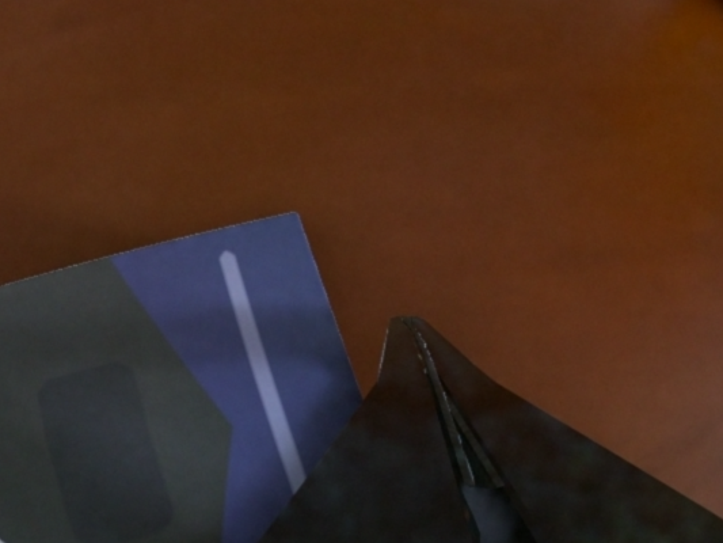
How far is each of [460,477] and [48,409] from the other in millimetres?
80

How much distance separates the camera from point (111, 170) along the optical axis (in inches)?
6.22

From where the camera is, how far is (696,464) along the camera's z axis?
0.14 metres

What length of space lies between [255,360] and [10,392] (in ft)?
0.17

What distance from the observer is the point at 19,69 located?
0.565 feet

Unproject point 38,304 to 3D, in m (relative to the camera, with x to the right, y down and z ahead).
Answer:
(-0.066, 0.006, 0.090)

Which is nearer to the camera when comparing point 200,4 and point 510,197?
point 510,197

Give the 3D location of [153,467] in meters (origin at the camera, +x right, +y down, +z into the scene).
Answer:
(-0.039, 0.037, 0.086)

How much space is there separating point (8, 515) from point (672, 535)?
10.6cm

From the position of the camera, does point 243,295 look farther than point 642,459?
No

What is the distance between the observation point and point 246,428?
0.307ft

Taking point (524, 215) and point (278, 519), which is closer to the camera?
point (278, 519)

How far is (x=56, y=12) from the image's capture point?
0.597 ft

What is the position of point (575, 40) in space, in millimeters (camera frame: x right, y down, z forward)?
(89, -95, 182)

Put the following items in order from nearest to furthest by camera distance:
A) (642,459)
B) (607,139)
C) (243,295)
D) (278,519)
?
(278,519) < (243,295) < (642,459) < (607,139)

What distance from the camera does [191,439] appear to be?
0.295 feet

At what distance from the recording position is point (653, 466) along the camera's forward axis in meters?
0.14

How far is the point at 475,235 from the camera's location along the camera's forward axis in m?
0.15

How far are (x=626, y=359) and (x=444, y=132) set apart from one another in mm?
95

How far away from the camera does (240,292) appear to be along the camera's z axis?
10.3 centimetres

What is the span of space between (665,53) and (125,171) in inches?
8.89

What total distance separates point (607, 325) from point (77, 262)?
0.17 meters

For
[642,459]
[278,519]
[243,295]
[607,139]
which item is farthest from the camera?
[607,139]
